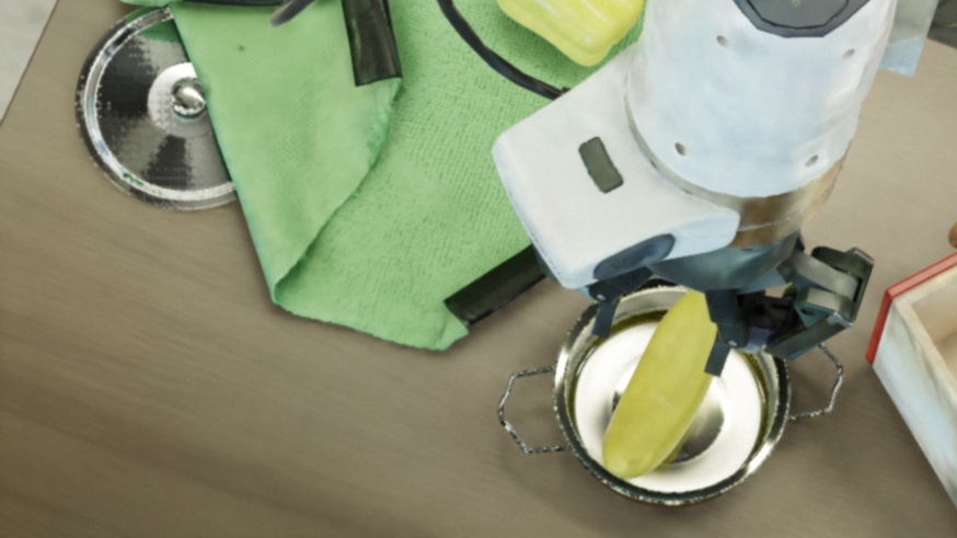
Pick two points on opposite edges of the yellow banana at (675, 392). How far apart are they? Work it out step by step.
Actual size ≈ 3.1 cm
Edges: (633, 371), (700, 405)
Size in the image = √((700 − 633)² + (405 − 371)²) = 75 px
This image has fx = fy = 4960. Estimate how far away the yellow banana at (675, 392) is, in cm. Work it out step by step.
Depth = focal length × actual size / size in the image = 4960 × 3.1 / 75 = 205.0 cm
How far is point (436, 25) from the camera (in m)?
2.16
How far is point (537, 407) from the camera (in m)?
2.10
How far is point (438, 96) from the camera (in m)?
2.15
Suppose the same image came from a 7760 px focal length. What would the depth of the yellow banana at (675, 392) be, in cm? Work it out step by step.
Depth = focal length × actual size / size in the image = 7760 × 3.1 / 75 = 320.7 cm
